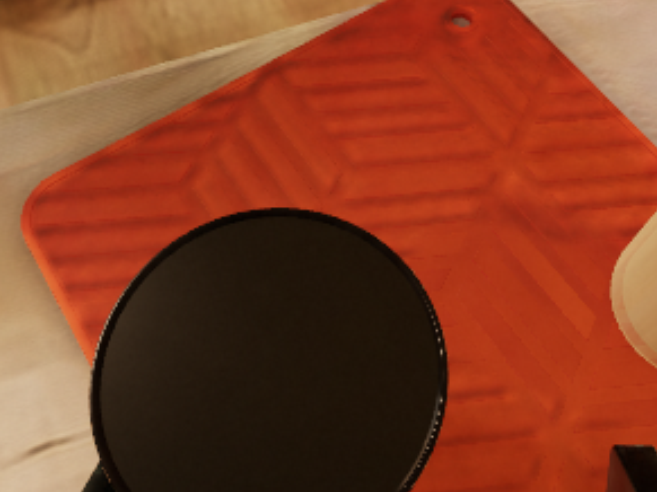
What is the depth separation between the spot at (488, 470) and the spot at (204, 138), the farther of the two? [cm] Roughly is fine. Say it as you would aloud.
four centimetres
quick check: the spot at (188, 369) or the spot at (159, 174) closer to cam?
the spot at (188, 369)
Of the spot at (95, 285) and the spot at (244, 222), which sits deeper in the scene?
the spot at (95, 285)
